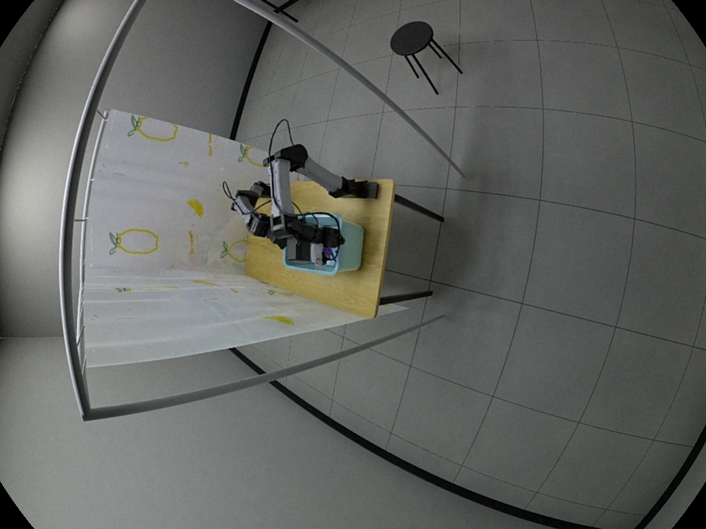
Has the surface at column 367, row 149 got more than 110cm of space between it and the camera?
Yes
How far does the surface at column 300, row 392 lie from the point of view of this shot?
250cm
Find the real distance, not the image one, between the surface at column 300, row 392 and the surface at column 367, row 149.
224cm
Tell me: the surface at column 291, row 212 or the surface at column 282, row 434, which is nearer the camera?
The surface at column 291, row 212
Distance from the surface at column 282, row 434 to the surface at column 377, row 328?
114cm
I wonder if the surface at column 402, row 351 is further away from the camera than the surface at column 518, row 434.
Yes
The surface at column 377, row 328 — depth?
201cm
